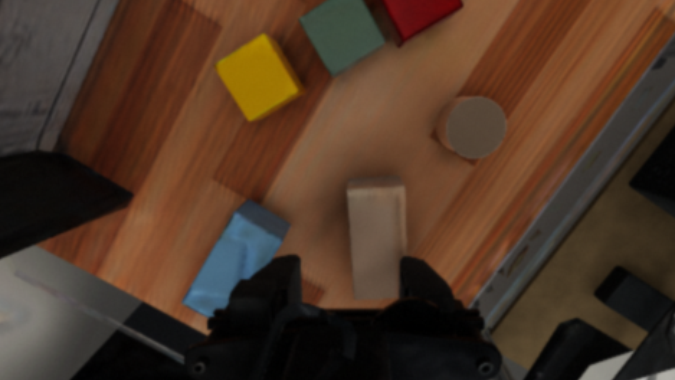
(1) For this photo, is the green cube at pixel column 346, row 26 or the surface at column 222, row 29 closer to the camera?
Solution: the green cube at pixel column 346, row 26
(2) Need depth of the red cube at pixel column 410, row 0 from the camera. Measure in inches.
Solution: approx. 7.6 inches
(3) How far back from the yellow cube at pixel column 268, row 82 is the surface at column 612, row 327 along the optical axis? Measure in inches.
Solution: approx. 17.3 inches
(4) Depth of the natural wood arch block at pixel column 380, row 238 from the viewer? Measure in inches.
Solution: approx. 8.6 inches
(5) What's the z-distance of the natural wood cylinder at pixel column 484, row 118 from the camera? Measure in inches.
Solution: approx. 7.9 inches
(6) Depth estimate for the surface at column 485, row 52, please. Measure in inches.
Solution: approx. 8.8 inches
(7) From where this photo was taken, how far away is the surface at column 128, row 285? Measure in inches.
Solution: approx. 10.3 inches
